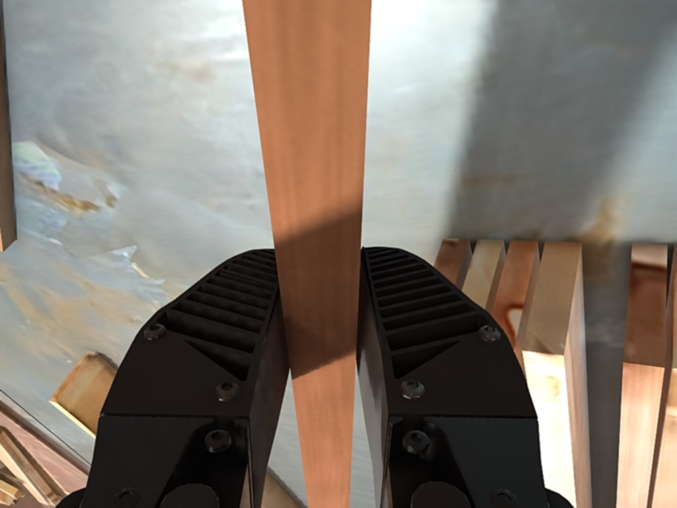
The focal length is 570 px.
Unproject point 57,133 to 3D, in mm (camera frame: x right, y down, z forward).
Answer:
(-169, -72, 344)

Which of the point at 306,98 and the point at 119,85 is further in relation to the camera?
the point at 119,85

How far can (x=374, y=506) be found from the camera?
2.066ft

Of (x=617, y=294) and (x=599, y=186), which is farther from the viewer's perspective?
(x=617, y=294)

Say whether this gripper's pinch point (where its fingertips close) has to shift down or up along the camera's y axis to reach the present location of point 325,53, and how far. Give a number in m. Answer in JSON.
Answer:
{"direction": "up", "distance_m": 0.032}

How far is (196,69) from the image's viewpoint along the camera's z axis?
26.7 centimetres

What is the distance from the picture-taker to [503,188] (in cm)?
25.1

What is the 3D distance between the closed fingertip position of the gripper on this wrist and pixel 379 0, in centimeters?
12.2

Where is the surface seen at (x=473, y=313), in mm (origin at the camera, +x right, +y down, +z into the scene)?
(25, 11, 108)

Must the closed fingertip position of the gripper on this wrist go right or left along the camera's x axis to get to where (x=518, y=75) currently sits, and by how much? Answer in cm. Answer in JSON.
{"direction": "right", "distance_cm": 7.0}

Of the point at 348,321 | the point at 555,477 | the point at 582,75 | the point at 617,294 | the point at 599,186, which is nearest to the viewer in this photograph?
the point at 348,321

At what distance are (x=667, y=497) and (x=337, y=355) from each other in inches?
8.95

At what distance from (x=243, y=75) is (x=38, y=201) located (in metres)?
0.24

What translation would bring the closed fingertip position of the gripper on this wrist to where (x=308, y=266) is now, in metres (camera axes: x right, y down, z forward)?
(-0.002, -0.006, -0.043)

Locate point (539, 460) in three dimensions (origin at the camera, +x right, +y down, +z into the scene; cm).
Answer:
(2.7, 2.8, 7.7)

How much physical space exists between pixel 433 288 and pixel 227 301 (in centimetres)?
4.1

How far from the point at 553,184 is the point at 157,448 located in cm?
20.5

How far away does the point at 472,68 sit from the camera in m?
0.22

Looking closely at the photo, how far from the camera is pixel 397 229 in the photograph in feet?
0.97

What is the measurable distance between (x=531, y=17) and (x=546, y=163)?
6.2 centimetres

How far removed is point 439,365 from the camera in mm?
94

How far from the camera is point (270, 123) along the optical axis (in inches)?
3.03

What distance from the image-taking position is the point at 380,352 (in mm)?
98

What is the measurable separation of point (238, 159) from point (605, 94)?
0.581 feet

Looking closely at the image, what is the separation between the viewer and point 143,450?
3.08 inches

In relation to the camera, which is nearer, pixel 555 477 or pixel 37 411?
pixel 555 477

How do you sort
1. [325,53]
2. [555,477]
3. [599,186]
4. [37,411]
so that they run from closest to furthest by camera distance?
[325,53] < [599,186] < [555,477] < [37,411]
